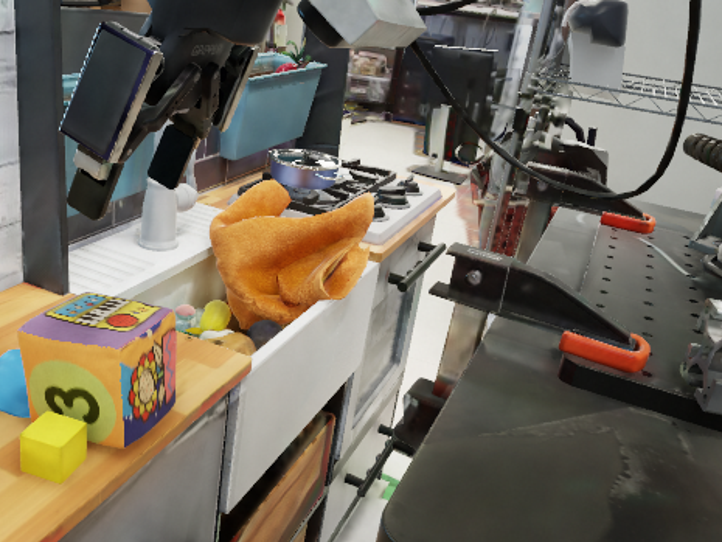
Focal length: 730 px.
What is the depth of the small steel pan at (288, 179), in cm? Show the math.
True size ≈ 10.1 cm
Edges: (270, 170), (341, 179)
Size in pixels = sqrt((341 - 270)^2 + (179 - 170)^2) = 72 px
Distance = focal length * true size / size in pixels = 730 * 10.1 / 72 = 102.4 cm
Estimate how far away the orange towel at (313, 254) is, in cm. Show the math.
True size ≈ 17.1 cm
Edges: (214, 254), (369, 254)
Size in pixels = 369 - 214 = 155 px
Distance = focal length * true size / size in pixels = 730 * 17.1 / 155 = 80.5 cm
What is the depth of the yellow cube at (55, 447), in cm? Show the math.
True size ≈ 4.6 cm
Edges: (20, 435), (86, 458)
Size in pixels = sqrt((86 - 20)^2 + (458 - 435)^2) = 70 px
Distance = focal length * true size / size in pixels = 730 * 4.6 / 70 = 48.0 cm
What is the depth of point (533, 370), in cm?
36.9
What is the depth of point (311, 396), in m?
0.808
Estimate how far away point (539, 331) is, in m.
0.413
